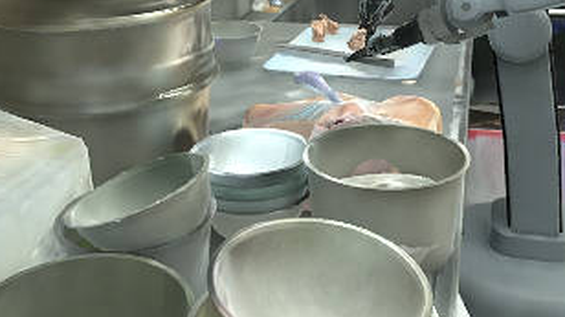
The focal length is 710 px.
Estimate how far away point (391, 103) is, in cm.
104.3
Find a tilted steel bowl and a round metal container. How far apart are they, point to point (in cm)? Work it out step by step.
Tilted steel bowl: at (114, 206), depth ~ 82.6 cm
Round metal container: at (334, 147), depth ~ 93.6 cm
Difference across the image ~ 27.5 cm
Depth difference = 93.6 - 82.6 = 11.0 cm
Straight-line distance = sqrt(difference across the image**2 + depth difference**2) = sqrt(27.5**2 + 11.0**2) = 29.6 cm
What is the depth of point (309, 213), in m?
0.986
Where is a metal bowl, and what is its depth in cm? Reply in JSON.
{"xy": [290, 284], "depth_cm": 63.2}
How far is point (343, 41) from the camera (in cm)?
179.5
